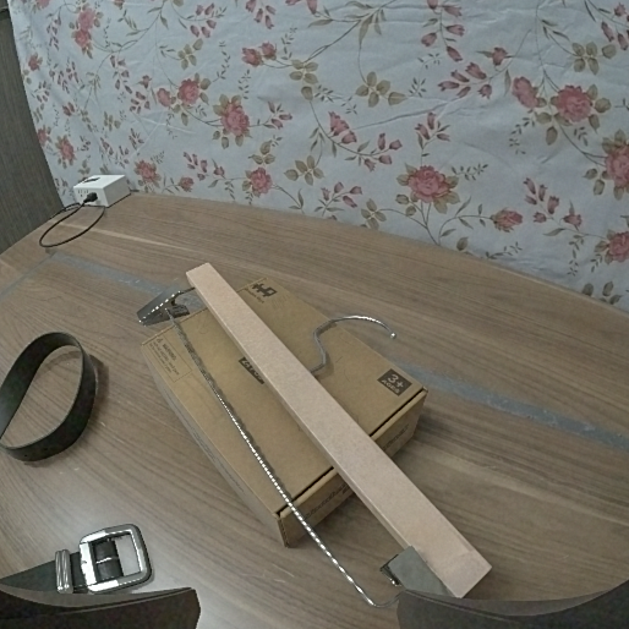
Give the depth of the black belt at x=34, y=450 relative to the camera. I need it in inches.
10.4
which is deeper pixel x=263, y=332 or the white power adapter box at x=107, y=187
white power adapter box at x=107, y=187
I wonder if the wooden hanger at x=406, y=519 is further away from the camera than pixel x=357, y=559.
no
Check whether the distance from the camera to pixel x=394, y=203 is below 10 inches.
no
Give me the range from the camera to pixel x=111, y=66. I need it in inches.
22.3
If you measured from the camera, how much farther would pixel x=502, y=179 be than pixel x=331, y=431 in inches?
9.1
What depth does the camera see pixel x=238, y=367 at in inches?
10.9
